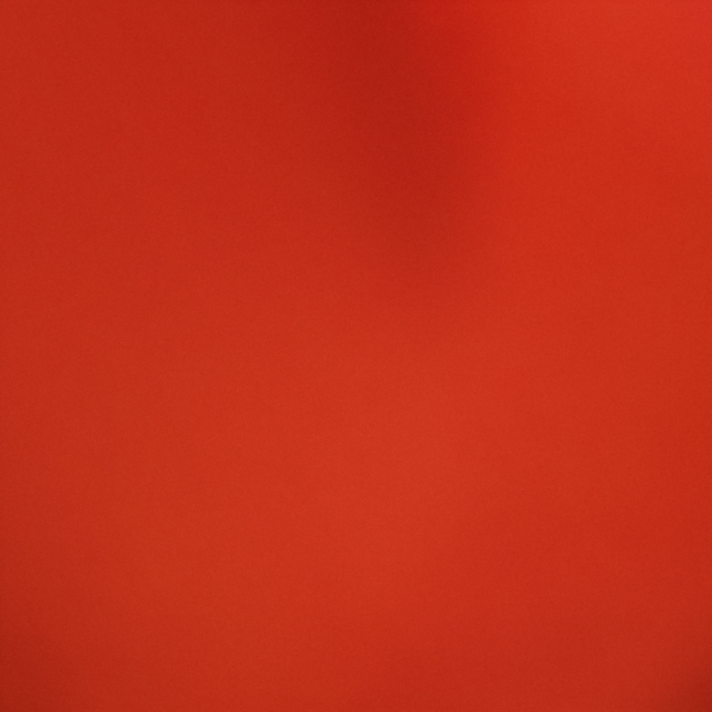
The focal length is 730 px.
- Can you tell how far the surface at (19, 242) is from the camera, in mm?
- 88 mm
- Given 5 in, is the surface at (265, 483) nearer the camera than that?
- Yes
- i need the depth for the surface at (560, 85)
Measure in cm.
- 9.7 cm
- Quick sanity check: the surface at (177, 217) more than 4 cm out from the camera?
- Yes
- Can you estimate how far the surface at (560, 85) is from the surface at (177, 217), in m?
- 0.053 m
